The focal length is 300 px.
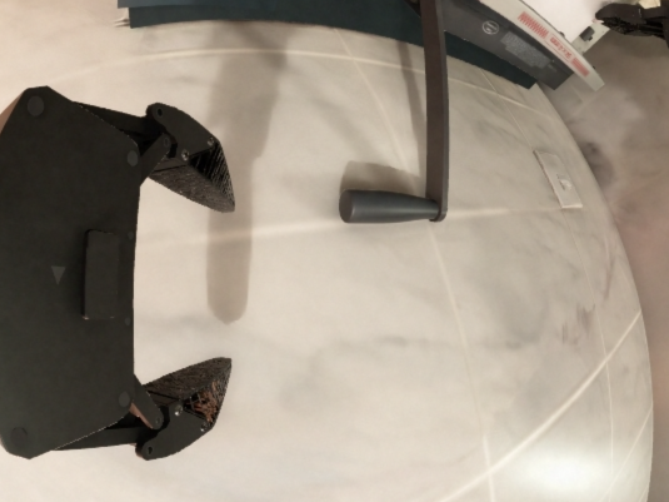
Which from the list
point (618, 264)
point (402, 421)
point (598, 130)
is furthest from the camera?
point (598, 130)

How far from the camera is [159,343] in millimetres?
177

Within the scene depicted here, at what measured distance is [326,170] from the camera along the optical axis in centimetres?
27.4

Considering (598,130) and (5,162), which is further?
(598,130)

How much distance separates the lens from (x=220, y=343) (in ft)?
0.629

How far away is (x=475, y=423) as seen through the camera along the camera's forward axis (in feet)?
0.749

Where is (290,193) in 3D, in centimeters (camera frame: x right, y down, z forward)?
(-3.7, -5.0, 25.3)

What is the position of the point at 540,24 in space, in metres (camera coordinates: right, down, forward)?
(0.248, -0.277, 0.229)

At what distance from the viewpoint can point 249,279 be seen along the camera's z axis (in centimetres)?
21.5

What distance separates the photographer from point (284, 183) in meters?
0.255

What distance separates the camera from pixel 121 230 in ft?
0.218

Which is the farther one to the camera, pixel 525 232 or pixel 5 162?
pixel 525 232

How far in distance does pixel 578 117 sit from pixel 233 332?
3.106ft

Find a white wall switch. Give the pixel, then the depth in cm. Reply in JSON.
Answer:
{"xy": [558, 190], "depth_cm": 42.4}

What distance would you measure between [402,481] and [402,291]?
6.49 inches

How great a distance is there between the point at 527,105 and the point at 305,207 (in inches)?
24.94

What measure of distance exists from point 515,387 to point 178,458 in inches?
12.62

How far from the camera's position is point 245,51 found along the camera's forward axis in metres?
0.310
